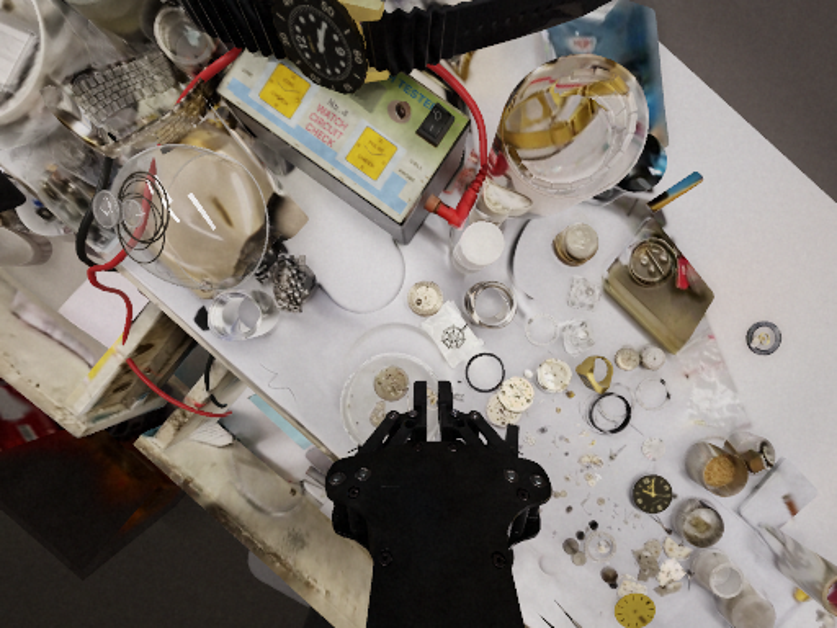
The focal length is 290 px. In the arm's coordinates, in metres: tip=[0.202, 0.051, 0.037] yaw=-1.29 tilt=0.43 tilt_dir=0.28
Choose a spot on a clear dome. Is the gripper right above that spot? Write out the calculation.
Clear dome: at (165, 200)
Where the gripper would land: (430, 377)
Offset right in the picture ≈ -0.136 m
Offset up in the picture ≈ 0.105 m
Picture right, in the arm's axes = (cos(yaw), sin(yaw)) = (cos(-1.29), sin(-1.29)) = (0.277, -0.961)
Picture up, in the arm's axes = (-sin(yaw), cos(yaw)) = (0.961, 0.277)
Move = offset right × picture right + offset up × picture up = -0.136 × (0.277, -0.961) + 0.105 × (0.961, 0.277) = (0.063, 0.160) m
New position = tip + move = (0.202, 0.051) + (0.063, 0.160) = (0.265, 0.211) m
Distance to move = √(0.063² + 0.160²) = 0.172 m
Lined up (within 0.02 m)? 0.172 ≥ 0.02, so no
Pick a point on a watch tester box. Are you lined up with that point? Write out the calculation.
Watch tester box: at (394, 154)
Where the gripper would land: (430, 377)
Offset right in the picture ≈ -0.024 m
Offset up in the picture ≈ 0.140 m
Picture right, in the arm's axes = (cos(yaw), sin(yaw)) = (cos(-1.29), sin(-1.29)) = (0.277, -0.961)
Picture up, in the arm's axes = (-sin(yaw), cos(yaw)) = (0.961, 0.277)
Move = offset right × picture right + offset up × picture up = -0.024 × (0.277, -0.961) + 0.140 × (0.961, 0.277) = (0.128, 0.062) m
New position = tip + move = (0.202, 0.051) + (0.128, 0.062) = (0.330, 0.113) m
Distance to move = √(0.128² + 0.062²) = 0.142 m
Lined up (within 0.02 m)? 0.142 ≥ 0.02, so no
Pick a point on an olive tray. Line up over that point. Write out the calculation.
Olive tray: at (677, 293)
Where the gripper would land: (430, 377)
Offset right in the picture ≈ 0.181 m
Offset up in the picture ≈ 0.064 m
Picture right, in the arm's axes = (cos(yaw), sin(yaw)) = (cos(-1.29), sin(-1.29)) = (0.277, -0.961)
Picture up, in the arm's axes = (-sin(yaw), cos(yaw)) = (0.961, 0.277)
Move = offset right × picture right + offset up × picture up = 0.181 × (0.277, -0.961) + 0.064 × (0.961, 0.277) = (0.112, -0.156) m
New position = tip + move = (0.202, 0.051) + (0.112, -0.156) = (0.314, -0.105) m
Distance to move = √(0.112² + (-0.156)²) = 0.192 m
Already lined up (within 0.02 m)? 0.192 ≥ 0.02, so no
